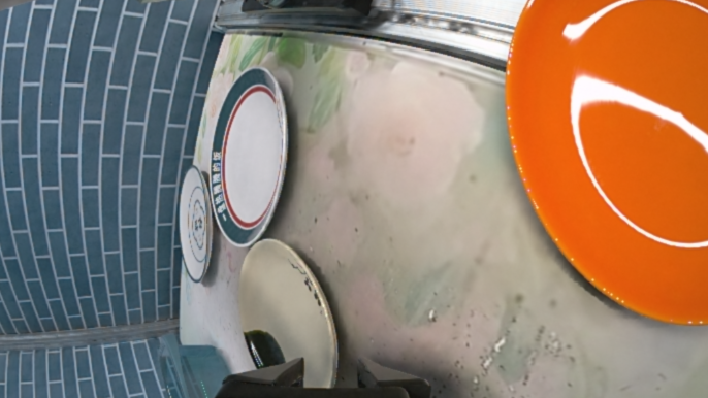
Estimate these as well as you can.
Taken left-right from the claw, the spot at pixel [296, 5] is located 2.7 cm to the left.
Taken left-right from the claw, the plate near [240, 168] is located 10.0 cm to the left.
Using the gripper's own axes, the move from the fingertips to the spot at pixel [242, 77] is 9.6 cm to the left, 23.5 cm up and 12.7 cm forward.
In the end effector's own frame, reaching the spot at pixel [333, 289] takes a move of 0.2 cm to the right, 4.0 cm up and 4.5 cm forward.
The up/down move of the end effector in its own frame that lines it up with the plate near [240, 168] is 14.0 cm up.
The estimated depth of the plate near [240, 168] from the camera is 32.1 cm.
